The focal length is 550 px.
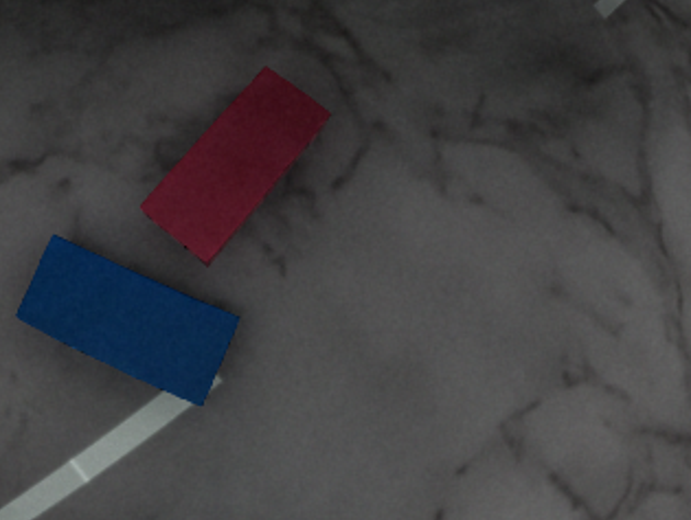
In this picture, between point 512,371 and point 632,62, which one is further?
point 632,62

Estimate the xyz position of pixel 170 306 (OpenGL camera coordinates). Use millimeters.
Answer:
(-34, -10, -105)

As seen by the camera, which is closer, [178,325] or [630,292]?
[178,325]

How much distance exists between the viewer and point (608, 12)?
15.0cm

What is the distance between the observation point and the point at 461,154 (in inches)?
5.15

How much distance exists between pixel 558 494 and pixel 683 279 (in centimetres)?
6.8

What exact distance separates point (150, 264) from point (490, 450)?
0.288 ft

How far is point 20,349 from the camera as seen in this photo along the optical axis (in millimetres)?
104

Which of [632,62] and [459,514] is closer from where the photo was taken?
[459,514]

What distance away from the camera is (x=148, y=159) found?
11.5cm

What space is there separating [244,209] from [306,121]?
0.079 feet

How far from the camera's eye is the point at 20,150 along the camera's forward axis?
0.109m

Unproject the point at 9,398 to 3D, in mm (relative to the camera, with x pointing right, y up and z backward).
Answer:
(-71, -33, -102)

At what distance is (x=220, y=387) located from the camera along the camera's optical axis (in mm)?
112

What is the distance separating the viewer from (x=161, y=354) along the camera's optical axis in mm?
104

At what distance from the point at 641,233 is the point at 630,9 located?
74 mm

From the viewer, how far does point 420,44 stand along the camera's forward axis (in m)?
0.134
